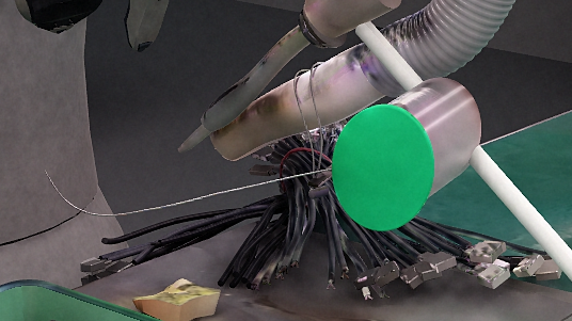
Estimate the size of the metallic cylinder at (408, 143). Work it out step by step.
Actual size ≈ 8.7 cm
Opposite edges: (341, 205), (467, 90)
Apparent size = √((467 - 341)² + (205 - 90)²) = 171 px
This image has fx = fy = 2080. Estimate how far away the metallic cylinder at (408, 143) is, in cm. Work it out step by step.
Depth = focal length · actual size / apparent size = 2080 · 8.7 / 171 = 105.8 cm
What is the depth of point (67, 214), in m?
1.325
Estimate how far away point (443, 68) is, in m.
1.105
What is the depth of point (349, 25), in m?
1.093
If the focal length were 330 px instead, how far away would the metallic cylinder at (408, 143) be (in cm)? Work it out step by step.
Depth = focal length · actual size / apparent size = 330 · 8.7 / 171 = 16.8 cm
